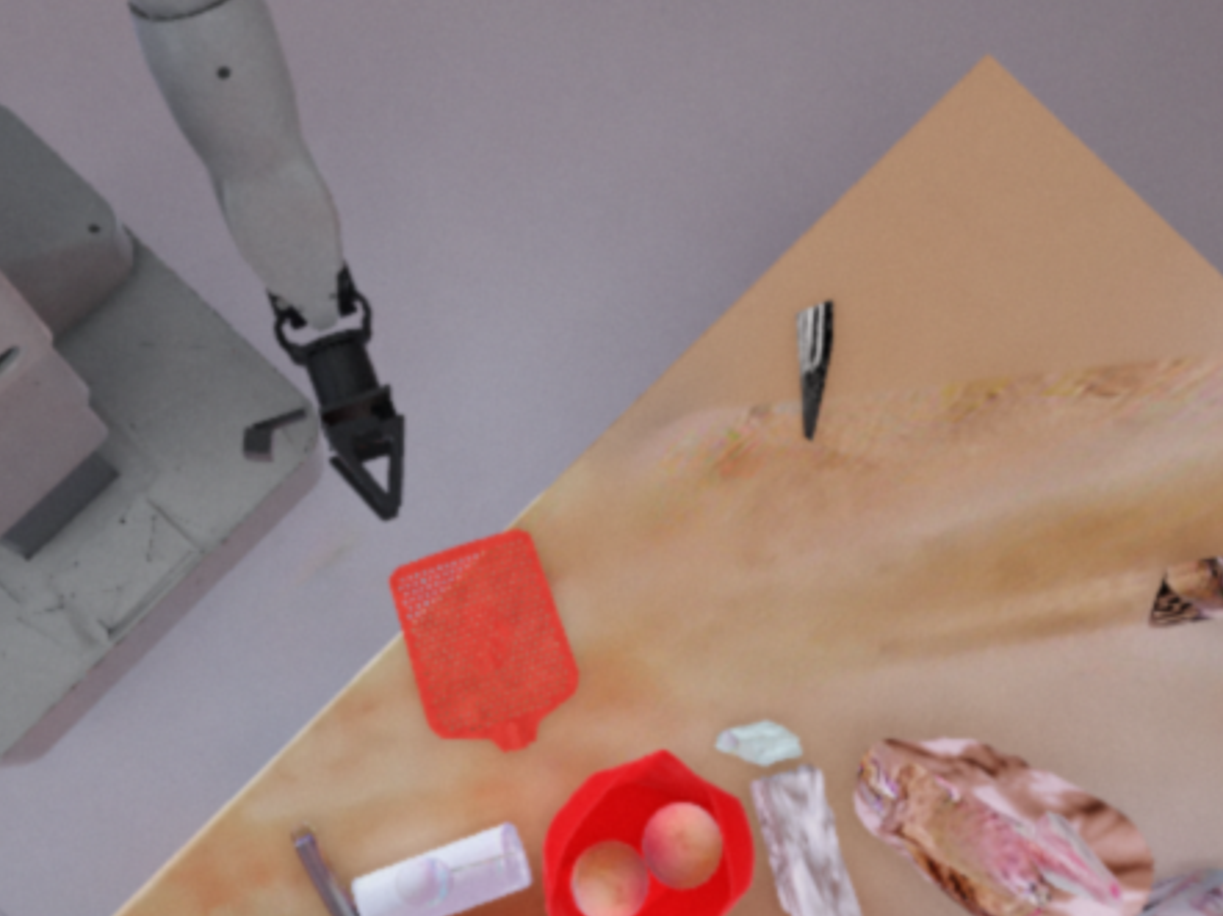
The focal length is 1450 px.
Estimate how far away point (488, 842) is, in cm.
119.6
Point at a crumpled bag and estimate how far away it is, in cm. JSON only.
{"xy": [795, 842], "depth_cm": 119.4}
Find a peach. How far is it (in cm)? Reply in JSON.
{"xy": [673, 831], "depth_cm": 120.3}
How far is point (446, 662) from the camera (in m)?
1.266
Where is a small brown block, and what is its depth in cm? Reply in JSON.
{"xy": [1185, 599], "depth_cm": 137.2}
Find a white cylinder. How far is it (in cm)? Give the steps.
Location: (441, 878)
Endpoints: (360, 912), (525, 852)
Apparent size = sqrt((525 - 360)**2 + (912 - 852)**2) = 176 px
Actual size ~ 13.9 cm
Distance = focal length * actual size / apparent size = 1450 * 13.9 / 176 = 114.5 cm
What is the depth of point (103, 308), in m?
1.537
